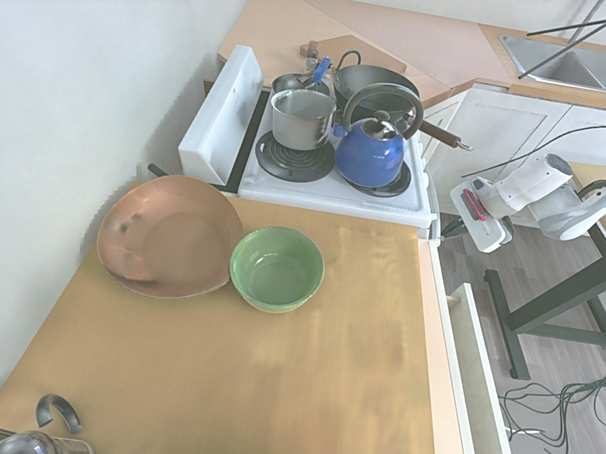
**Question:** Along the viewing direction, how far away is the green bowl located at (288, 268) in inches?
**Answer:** Close to 24.4 in.

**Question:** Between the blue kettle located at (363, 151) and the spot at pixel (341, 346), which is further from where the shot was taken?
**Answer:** The farther one is the blue kettle located at (363, 151).

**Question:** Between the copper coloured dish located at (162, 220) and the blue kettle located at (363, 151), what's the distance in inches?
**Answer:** About 17.6 in.

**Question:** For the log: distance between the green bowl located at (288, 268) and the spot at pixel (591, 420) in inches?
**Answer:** Roughly 64.9 in.

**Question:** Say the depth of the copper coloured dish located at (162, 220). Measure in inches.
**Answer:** Depth: 25.7 in.

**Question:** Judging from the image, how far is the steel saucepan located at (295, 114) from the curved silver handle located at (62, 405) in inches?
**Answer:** Straight line: 29.7 in.

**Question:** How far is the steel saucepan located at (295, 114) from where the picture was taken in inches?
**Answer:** About 33.6 in from the camera.

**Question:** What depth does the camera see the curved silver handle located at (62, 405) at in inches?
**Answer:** It's 16.7 in away.

